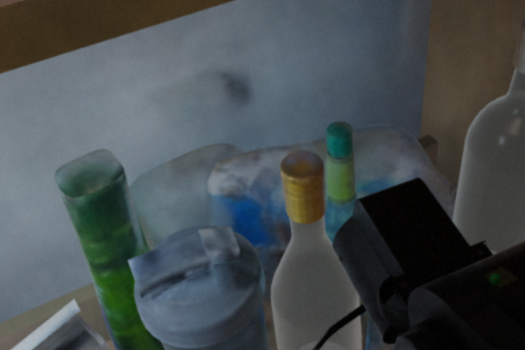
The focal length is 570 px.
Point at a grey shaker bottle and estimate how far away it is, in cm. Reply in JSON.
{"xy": [209, 281], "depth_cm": 39.6}
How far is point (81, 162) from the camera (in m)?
0.443
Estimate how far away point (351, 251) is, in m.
0.303
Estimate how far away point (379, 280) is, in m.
0.287
